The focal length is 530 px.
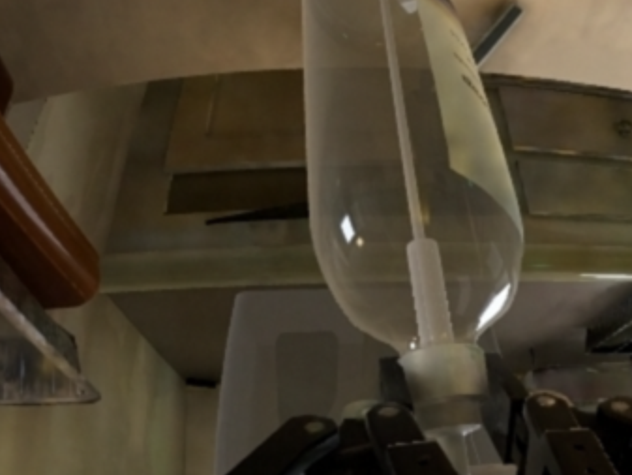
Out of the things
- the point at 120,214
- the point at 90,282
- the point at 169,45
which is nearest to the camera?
the point at 90,282

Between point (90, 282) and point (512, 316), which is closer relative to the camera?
point (90, 282)

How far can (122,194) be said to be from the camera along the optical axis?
789 millimetres

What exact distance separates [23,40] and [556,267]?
64.9cm

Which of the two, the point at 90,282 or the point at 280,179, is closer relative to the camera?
the point at 90,282

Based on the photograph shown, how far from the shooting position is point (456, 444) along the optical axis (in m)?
0.145

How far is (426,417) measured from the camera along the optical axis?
14.8 cm

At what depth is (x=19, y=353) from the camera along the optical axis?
37.9 cm

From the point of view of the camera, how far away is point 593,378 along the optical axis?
910mm

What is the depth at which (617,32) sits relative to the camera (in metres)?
0.336

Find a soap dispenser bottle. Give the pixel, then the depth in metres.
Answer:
[387,91], 0.164 metres

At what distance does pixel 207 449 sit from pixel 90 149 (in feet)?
2.208

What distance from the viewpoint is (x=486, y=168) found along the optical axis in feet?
0.519

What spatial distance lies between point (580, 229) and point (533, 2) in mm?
496

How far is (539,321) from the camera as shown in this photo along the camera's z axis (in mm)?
839

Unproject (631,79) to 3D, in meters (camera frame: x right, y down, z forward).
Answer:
(0.249, -0.141, 0.373)

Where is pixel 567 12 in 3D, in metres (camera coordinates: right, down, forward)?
(0.169, -0.168, 0.328)

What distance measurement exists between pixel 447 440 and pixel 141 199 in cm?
71.3
